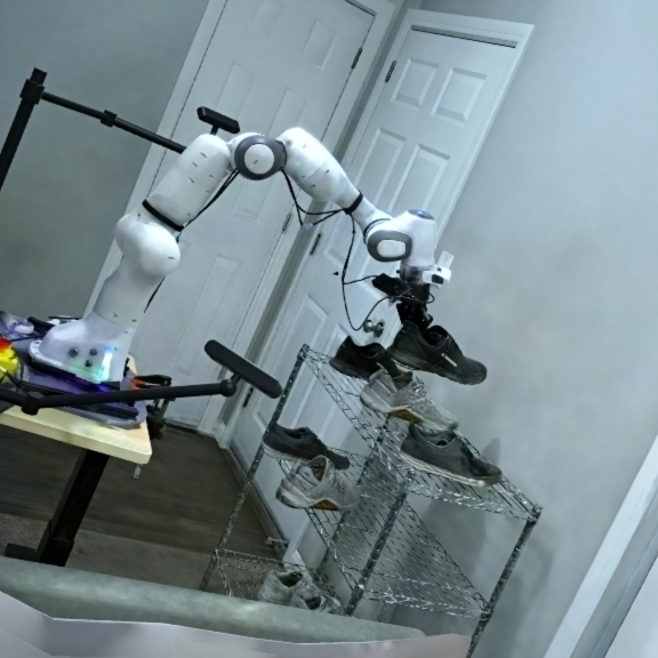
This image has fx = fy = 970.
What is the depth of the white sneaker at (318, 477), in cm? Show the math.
Real size ≈ 14.2 cm
Endpoints: (317, 509), (320, 455)
Apparent size = sqrt((320 - 317)^2 + (509 - 455)^2) = 54 px
Distance = focal length * real size / apparent size = 970 * 14.2 / 54 = 255.1 cm
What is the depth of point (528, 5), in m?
3.330
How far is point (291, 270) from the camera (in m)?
4.366
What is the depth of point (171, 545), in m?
3.340
